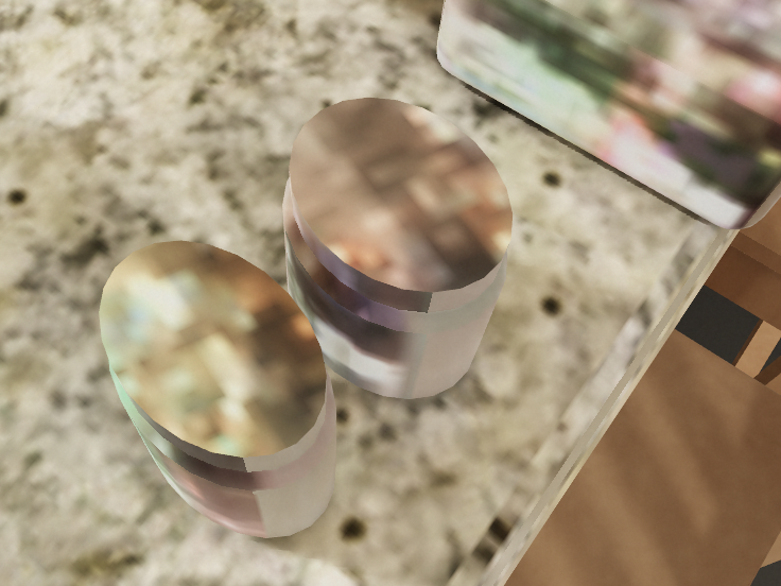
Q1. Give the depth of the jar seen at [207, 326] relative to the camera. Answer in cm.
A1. Around 18.9 centimeters.

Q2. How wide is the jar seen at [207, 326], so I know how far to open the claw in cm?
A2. Somewhere near 4.0 centimeters.

